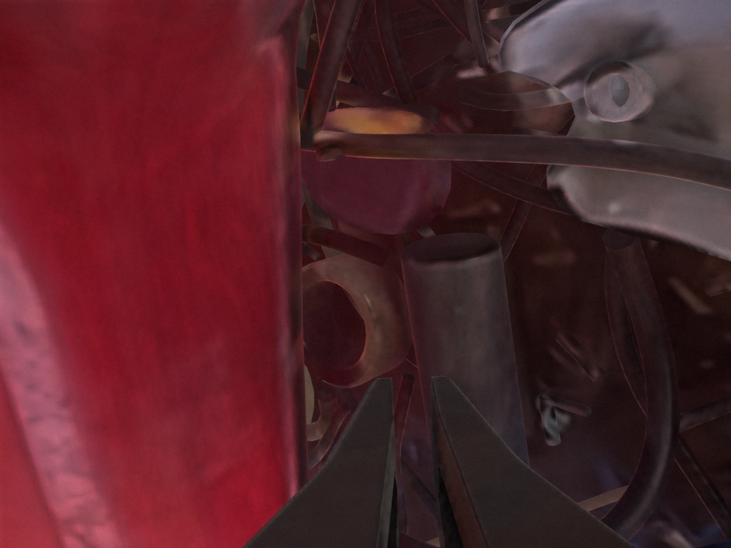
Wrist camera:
Need to know the nearer one: point (7,431) or point (365,526). Use a full sentence.
Answer: When point (7,431) and point (365,526) are compared by distance to the camera, the closer is point (365,526).
Find the distance between point (345,172) and the camera. Use a full sentence.
Answer: In this image, the depth of point (345,172) is roughly 156 millimeters.
Give me the depth of point (492,503). Use a full sentence.
Answer: From the viewpoint of this photo, point (492,503) is 69 millimeters away.
Point (670,347) vs point (11,103), which is nearer the lens? Use a full sentence.
Answer: In the depth comparison of point (670,347) and point (11,103), the closer one is point (11,103).
Would you say point (59,297) lies more than 60 millimeters from where the camera is?
Answer: yep
need distance point (670,347) to point (7,431)
Use a full sentence.
Answer: Between point (670,347) and point (7,431), the distance is 115 millimeters.
